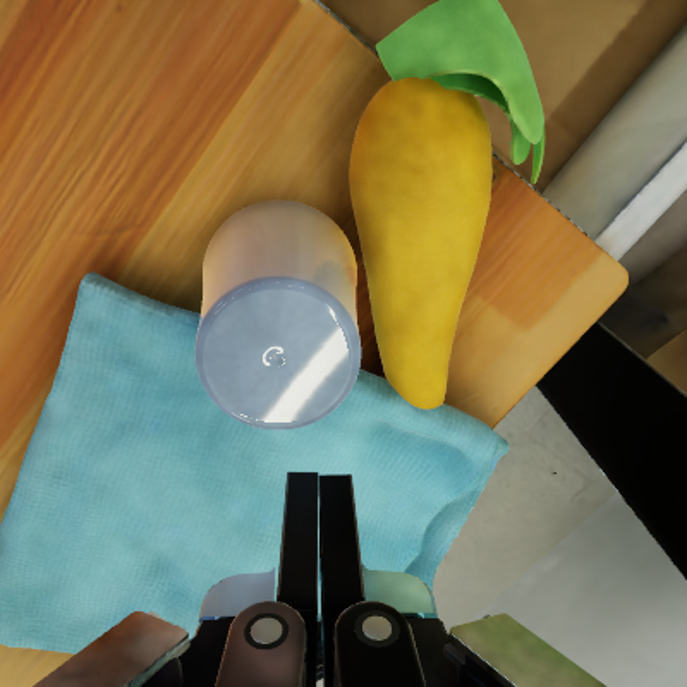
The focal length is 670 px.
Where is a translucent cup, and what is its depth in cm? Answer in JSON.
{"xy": [280, 261], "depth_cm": 16.0}
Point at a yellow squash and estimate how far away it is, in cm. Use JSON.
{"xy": [438, 237], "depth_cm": 17.6}
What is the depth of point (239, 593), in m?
0.116
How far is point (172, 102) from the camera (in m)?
0.195
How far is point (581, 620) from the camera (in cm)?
104.8
